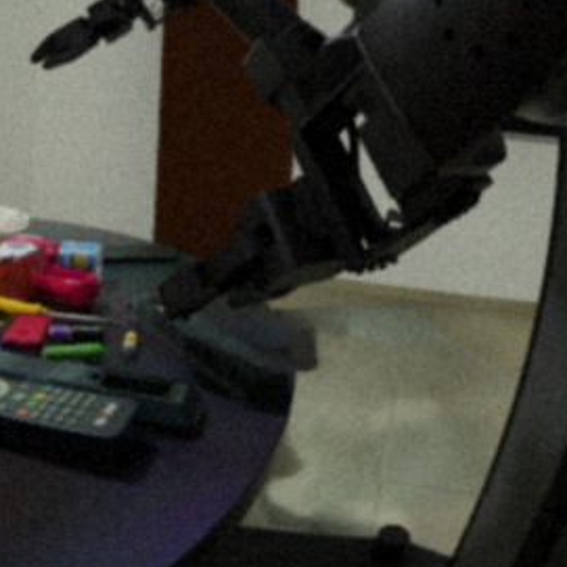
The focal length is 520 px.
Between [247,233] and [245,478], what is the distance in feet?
0.502

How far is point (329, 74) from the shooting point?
1.894 feet

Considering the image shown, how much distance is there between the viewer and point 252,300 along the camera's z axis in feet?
1.513

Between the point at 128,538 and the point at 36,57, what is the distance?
62.9cm

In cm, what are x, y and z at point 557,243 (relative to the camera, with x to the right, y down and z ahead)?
(25.3, -2.3, 43.6)

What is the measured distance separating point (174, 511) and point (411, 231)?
7.61 inches

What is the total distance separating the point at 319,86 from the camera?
33.8 cm

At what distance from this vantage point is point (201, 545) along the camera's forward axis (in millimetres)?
243

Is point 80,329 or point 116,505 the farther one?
point 80,329

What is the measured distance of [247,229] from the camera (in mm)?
340

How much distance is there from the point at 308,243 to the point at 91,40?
59.5 centimetres

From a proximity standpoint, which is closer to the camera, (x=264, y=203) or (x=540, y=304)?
(x=264, y=203)

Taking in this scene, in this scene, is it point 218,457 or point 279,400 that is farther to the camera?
point 279,400

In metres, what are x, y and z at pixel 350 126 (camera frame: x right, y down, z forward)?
(0.044, -0.094, 0.313)

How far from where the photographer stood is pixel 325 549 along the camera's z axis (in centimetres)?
77.7

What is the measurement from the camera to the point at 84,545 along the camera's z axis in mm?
222

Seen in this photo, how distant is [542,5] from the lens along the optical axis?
0.509 feet
